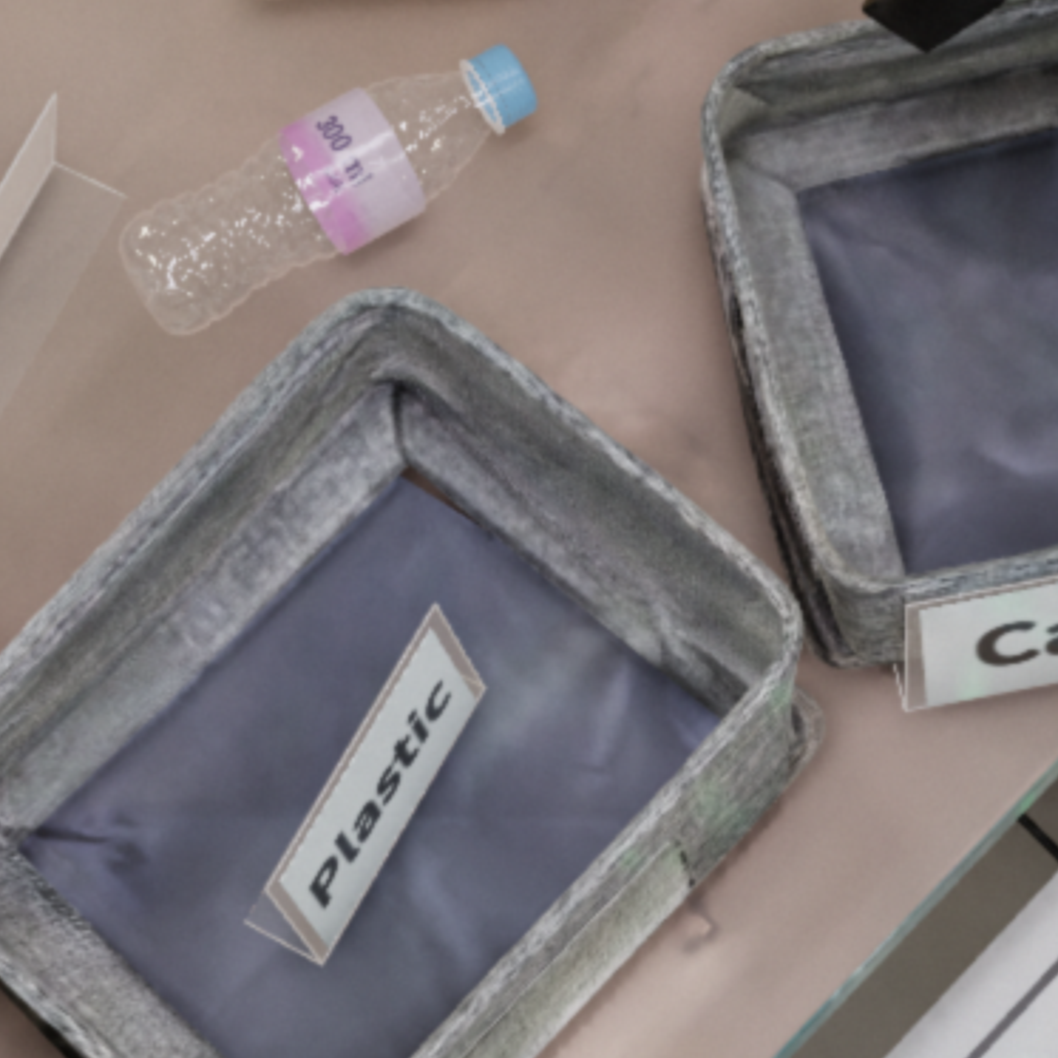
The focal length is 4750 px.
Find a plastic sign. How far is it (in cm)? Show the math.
Position in the image: (319, 880)
Edges: (282, 944), (459, 644)
Span in pixels = √((459 - 282)² + (944 - 644)²) = 348 px
Real span ≈ 12.9 cm
Depth = focal length · real span / span in pixels = 4750 · 12.9 / 348 = 176.1 cm
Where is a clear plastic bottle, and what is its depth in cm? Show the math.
Position in the image: (350, 177)
Edges: (139, 292), (487, 92)
Span in pixels = √((487 - 139)² + (292 - 92)²) = 401 px
Real span ≈ 15.5 cm
Depth = focal length · real span / span in pixels = 4750 · 15.5 / 401 = 183.6 cm
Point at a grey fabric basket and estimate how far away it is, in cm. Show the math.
Position in the image: (109, 852)
Edges: (113, 530), (601, 987)
Span in pixels = √((601 - 113)² + (987 - 530)²) = 669 px
Real span ≈ 24.0 cm
Depth = focal length · real span / span in pixels = 4750 · 24.0 / 669 = 170.4 cm
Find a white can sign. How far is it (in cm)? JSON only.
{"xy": [943, 667], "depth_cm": 173.5}
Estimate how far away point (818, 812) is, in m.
1.754
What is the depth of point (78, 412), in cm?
183.1
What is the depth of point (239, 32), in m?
1.875
